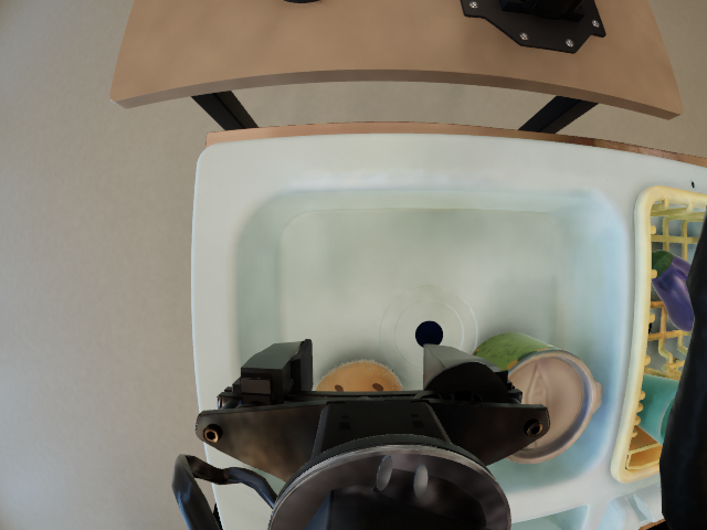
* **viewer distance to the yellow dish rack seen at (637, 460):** 0.16 m
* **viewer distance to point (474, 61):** 0.27 m
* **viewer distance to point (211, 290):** 0.17 m
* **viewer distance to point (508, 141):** 0.16 m
